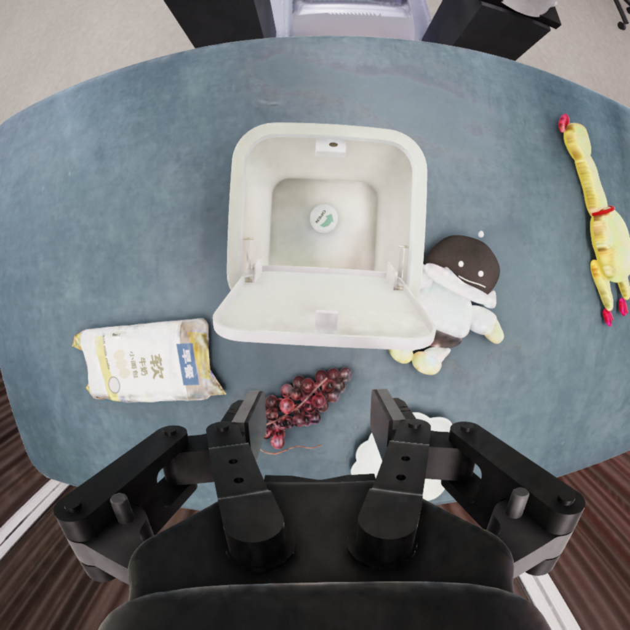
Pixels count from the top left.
The dark red grapes at (325, 389) is at a depth of 39.4 cm.
Between the surface at (514, 216) and the white bin at (353, 277), the greater distance from the camera belongs to the surface at (514, 216).
The yellow rubber chicken at (614, 269) appears at a camera distance of 32.8 cm.
